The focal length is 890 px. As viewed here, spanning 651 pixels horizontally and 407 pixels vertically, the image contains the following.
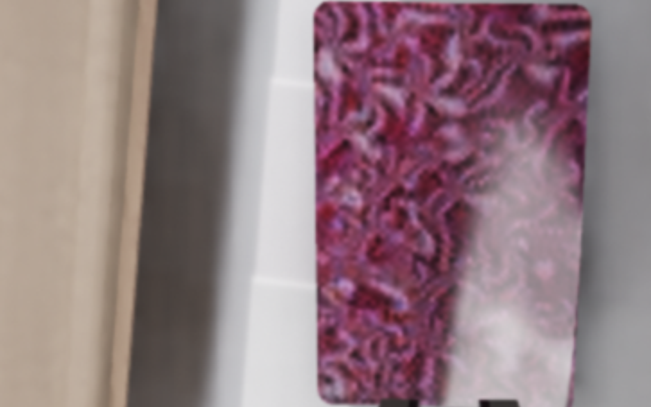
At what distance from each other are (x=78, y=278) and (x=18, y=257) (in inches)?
0.44

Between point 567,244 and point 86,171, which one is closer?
point 86,171

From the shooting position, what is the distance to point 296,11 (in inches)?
7.49

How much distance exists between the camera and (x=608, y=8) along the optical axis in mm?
180

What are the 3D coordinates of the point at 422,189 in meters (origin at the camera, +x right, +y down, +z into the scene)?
(0.021, -0.003, 0.190)

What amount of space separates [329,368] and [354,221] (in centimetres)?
3.4

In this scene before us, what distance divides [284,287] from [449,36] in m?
0.065

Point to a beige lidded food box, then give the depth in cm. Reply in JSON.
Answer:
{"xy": [128, 225], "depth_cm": 15.8}

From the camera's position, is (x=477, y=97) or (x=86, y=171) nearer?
(x=86, y=171)

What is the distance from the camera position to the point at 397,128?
0.618ft

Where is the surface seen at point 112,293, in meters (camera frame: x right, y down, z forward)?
(-0.037, 0.016, 0.158)

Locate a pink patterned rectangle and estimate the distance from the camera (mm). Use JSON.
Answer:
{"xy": [468, 253], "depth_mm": 190}

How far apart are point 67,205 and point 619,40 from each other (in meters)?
0.112

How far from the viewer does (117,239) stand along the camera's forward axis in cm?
15.6

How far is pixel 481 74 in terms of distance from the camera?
185mm

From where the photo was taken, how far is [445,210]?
19.0 centimetres

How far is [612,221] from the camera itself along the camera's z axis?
0.609 ft

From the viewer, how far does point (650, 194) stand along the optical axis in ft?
0.603
